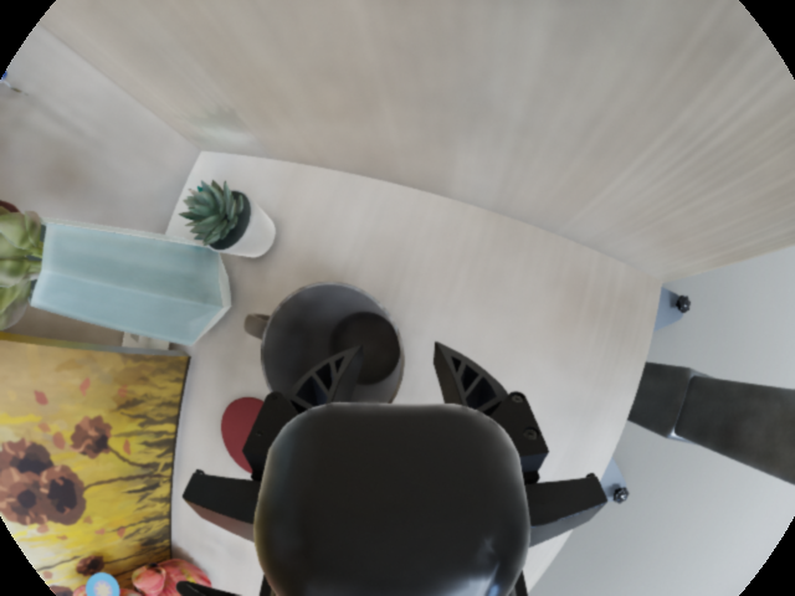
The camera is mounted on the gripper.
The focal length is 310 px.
| forward distance from the jaw tips along the approach axis to the light blue vase at (191, 294) | 5.3 cm |
| the light blue vase at (191, 294) side relative to gripper (left/right) | left |
| axial distance tip to the small potted succulent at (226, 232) | 8.5 cm |
| left/right shift for the small potted succulent | left by 14.2 cm |
| measured fingertip distance to the surface at (265, 240) | 18.3 cm |
| fingertips to the surface at (277, 355) | left by 7.8 cm, then down by 1.2 cm, then forward by 1.0 cm |
| alignment offset from the tool axis to the surface at (158, 251) | left by 18.5 cm, then up by 5.4 cm |
